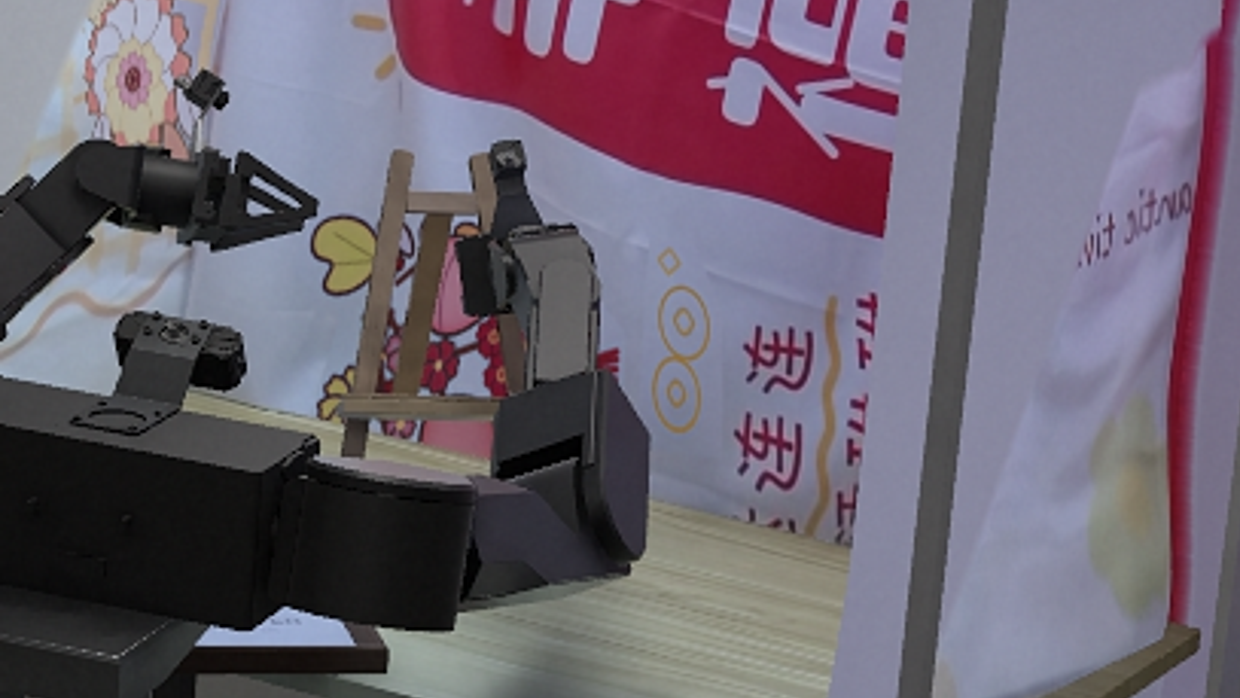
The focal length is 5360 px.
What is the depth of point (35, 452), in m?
3.716
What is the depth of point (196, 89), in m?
4.413
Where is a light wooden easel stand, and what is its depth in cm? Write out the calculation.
Location: (406, 376)
Endpoints: (409, 152), (421, 420)
Apparent size = sqrt((421 - 409)**2 + (420 - 152)**2) = 268 px
True size ~ 23.2 cm
Depth = focal length * true size / apparent size = 5360 * 23.2 / 268 = 464.0 cm
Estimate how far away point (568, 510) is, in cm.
401.1
